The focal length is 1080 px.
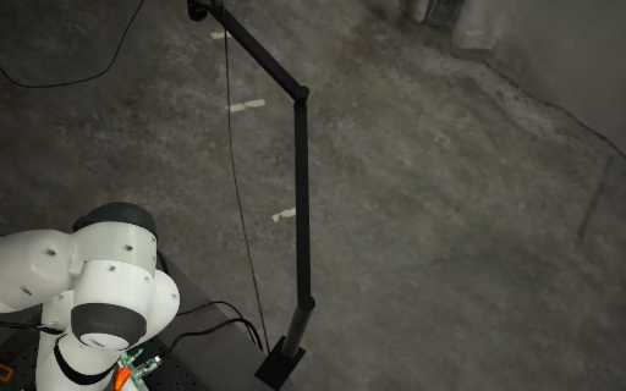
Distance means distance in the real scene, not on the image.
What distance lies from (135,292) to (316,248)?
5.878ft

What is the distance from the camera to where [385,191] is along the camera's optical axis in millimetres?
3377

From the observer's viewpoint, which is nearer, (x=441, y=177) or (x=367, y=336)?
(x=367, y=336)

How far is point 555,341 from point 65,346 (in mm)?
1907

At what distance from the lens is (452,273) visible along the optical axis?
3292 mm

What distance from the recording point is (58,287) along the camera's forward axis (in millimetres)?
1497

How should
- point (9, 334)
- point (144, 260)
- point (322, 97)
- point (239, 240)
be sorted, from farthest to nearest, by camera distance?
point (322, 97), point (239, 240), point (9, 334), point (144, 260)

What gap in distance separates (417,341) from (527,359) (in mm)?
335

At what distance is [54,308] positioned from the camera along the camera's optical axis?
70.56 inches

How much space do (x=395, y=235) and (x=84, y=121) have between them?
1029mm

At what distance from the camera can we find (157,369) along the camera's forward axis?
2.18 metres

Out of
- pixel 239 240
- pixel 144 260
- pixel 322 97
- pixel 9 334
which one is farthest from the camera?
pixel 322 97

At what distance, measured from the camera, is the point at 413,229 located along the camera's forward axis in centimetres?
333.6

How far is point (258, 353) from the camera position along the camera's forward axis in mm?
2229

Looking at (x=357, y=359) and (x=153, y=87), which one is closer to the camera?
(x=357, y=359)

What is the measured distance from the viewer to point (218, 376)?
220.1cm

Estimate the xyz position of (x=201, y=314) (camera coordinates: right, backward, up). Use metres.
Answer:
(-0.234, -2.251, -0.250)

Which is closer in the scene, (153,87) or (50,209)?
(50,209)

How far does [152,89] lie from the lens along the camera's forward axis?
3.42m

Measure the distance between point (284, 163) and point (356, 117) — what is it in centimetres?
29.0

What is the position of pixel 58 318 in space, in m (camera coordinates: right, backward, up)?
(-0.423, -1.782, -0.204)

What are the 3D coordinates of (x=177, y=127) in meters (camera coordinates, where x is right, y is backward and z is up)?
(-0.425, -3.380, 0.213)

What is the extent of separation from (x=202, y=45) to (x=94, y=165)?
0.55 meters
